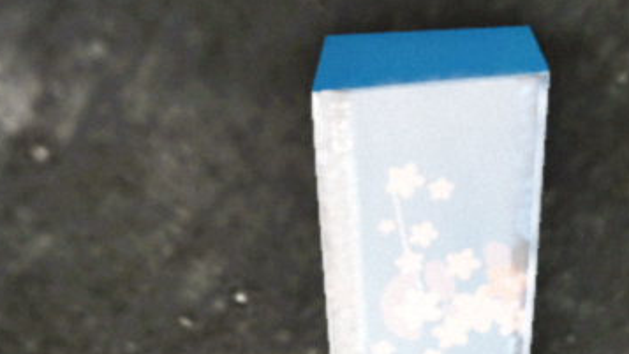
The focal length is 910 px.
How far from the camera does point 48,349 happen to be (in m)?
0.276

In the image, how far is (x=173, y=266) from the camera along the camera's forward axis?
25.9 centimetres

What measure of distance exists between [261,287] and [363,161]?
0.076m

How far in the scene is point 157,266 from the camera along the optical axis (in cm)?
25.9

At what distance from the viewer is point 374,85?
0.622 ft

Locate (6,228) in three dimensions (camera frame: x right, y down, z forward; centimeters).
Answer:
(-8.2, 1.4, 25.7)

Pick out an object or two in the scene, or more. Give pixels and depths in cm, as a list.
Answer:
- long blue box (427,265): 21.0 cm

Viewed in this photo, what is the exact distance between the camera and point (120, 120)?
0.239 metres

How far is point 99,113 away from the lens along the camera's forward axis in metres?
0.239

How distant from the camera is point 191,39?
0.227 meters

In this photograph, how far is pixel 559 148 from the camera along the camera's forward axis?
23.2 centimetres

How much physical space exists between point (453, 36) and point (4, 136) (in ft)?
0.388

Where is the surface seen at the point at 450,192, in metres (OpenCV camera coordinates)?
(0.030, 0.004, 0.201)
